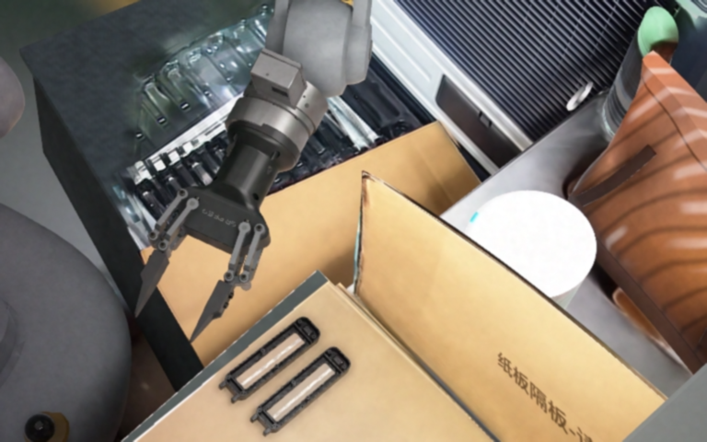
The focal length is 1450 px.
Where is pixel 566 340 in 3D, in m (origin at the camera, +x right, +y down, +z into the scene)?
(0.188, 0.105, 1.275)

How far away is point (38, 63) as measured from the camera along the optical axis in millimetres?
2164

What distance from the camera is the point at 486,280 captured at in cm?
130.7

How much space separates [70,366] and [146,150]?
1.100 feet

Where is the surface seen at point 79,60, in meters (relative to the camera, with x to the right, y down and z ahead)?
(-0.411, -0.241, 2.175)

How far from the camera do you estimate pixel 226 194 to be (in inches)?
50.76

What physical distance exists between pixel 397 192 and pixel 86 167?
981 mm

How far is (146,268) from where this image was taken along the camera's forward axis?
4.175 feet

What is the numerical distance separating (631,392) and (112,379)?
3.233 ft

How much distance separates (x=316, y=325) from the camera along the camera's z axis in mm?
1563

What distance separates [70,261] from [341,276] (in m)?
0.40

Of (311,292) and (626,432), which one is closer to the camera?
(626,432)

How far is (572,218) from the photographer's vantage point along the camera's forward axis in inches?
55.50

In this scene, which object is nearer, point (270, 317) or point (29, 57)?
point (270, 317)

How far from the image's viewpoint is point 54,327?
2038 mm

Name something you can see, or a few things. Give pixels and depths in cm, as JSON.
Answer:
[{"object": "upright brown cardboard", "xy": [496, 331], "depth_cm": 137.0}]

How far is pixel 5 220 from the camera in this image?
2116 mm

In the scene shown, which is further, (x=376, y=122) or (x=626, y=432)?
(x=376, y=122)
